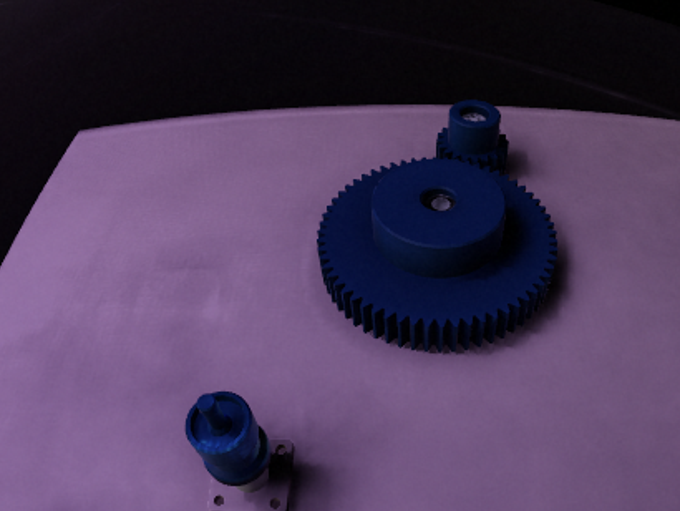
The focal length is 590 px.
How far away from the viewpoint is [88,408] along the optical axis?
13.6 cm

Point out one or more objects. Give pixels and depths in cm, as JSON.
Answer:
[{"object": "blue cylindrical connector", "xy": [224, 430], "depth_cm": 10.0}, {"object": "small blue toothed cylinder", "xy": [480, 138], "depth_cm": 16.6}, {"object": "blue round disc", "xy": [375, 236], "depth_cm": 14.6}]

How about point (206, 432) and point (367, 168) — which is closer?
point (206, 432)

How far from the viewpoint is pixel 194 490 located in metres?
0.119

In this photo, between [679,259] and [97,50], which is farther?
[97,50]

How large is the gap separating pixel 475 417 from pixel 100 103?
22.1 centimetres

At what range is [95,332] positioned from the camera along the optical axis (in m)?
0.153

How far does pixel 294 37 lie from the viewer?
0.275 m

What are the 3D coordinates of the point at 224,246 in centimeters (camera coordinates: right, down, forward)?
(-3.3, -0.3, 16.9)

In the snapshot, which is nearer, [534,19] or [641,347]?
[641,347]

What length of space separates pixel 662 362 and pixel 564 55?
170 millimetres

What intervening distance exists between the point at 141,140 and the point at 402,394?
5.70 inches

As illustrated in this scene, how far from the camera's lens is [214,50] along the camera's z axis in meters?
0.275

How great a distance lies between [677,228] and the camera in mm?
158

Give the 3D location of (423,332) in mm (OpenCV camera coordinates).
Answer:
(19, 18, 133)

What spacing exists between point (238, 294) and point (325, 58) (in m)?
0.141

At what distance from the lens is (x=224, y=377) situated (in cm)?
13.8

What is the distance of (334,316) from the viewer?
0.484 feet
